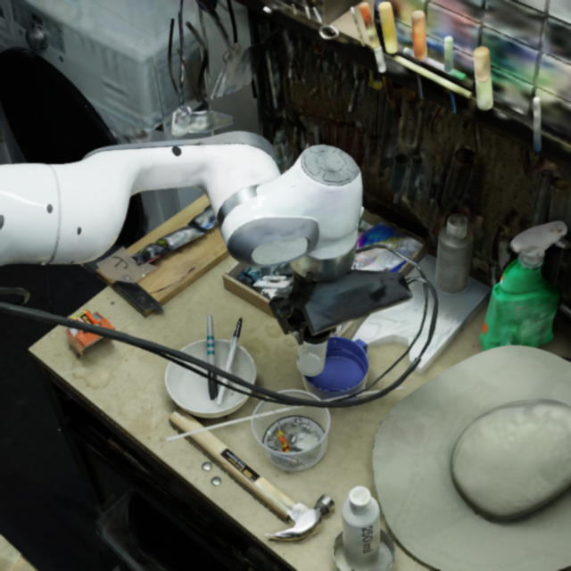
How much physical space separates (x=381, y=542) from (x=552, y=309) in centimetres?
45.4

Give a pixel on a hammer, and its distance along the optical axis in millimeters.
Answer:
[302, 517], 1477 millimeters

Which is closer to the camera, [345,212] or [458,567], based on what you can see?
[345,212]

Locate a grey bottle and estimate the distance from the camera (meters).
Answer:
(455, 265), 1.674 meters

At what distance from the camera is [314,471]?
1.550 meters

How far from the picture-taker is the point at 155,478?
1.730m

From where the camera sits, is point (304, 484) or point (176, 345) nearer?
point (304, 484)

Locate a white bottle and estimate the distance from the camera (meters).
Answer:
[361,541], 1.366 meters

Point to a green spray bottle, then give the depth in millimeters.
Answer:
(525, 319), 1602 millimeters

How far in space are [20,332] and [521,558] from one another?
6.307ft

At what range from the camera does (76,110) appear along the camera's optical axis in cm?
237.6

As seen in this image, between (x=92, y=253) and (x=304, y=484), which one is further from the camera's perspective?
(x=304, y=484)

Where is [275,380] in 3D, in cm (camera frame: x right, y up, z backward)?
(-1.7, -15.3, -166.2)

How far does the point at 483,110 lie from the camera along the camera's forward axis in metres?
1.187

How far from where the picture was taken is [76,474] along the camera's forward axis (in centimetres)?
265.4

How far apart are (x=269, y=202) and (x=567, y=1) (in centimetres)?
39.4

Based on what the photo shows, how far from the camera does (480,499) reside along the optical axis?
1430 millimetres

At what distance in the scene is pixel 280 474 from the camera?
1.550m

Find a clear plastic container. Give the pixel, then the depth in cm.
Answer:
(290, 463), 152.7 cm

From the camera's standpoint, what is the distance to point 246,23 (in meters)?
1.855

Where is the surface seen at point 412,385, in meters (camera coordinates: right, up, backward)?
(0.202, -0.160, -1.640)

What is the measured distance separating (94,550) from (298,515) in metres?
1.178
